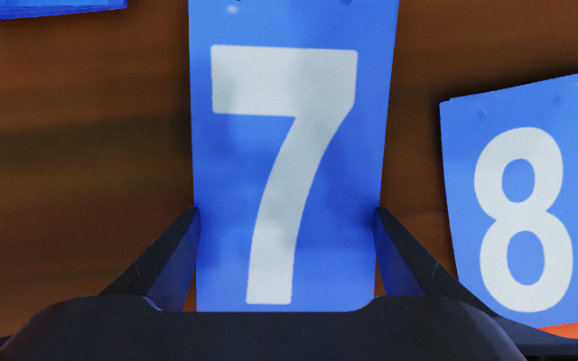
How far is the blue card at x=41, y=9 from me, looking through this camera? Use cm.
16.2 centimetres

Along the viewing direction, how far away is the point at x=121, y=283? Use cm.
10.0 centimetres

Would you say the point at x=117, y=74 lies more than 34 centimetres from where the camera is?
no

